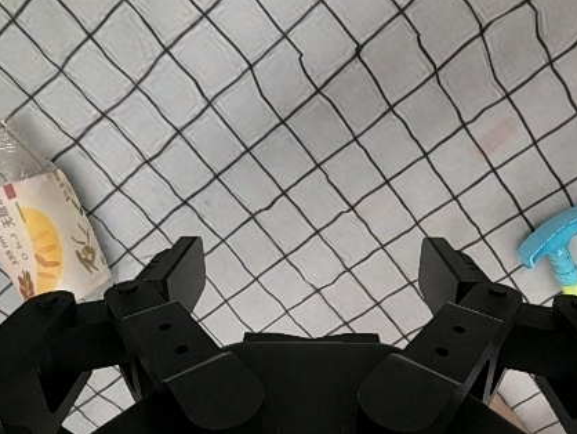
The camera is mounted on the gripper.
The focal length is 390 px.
the depth at the clear plastic bottle @ <42, 196>? [cm] Digits only.
Answer: 31
For this photo, is the surface at <264, 384> or the surface at <118, 300> closer to the camera?
Answer: surface at <264, 384>
What's the depth of the surface at <112, 351> in this frame? [cm] Digits only.
Answer: 10
What depth does the camera see the surface at <7, 371> at? [cm] Digits only.
Answer: 8
